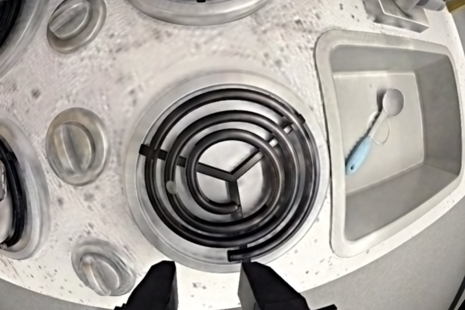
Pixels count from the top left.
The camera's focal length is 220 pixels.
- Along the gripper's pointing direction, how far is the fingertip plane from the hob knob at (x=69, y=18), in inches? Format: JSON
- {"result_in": 1.1}
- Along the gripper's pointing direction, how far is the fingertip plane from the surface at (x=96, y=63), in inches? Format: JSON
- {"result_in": 1.6}
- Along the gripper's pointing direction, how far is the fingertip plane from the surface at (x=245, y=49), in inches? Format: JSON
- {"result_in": 1.6}
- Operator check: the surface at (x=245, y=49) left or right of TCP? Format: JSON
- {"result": "right"}
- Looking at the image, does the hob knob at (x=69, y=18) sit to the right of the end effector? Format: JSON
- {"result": false}
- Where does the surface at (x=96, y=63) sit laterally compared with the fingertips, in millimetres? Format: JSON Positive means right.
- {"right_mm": -77}
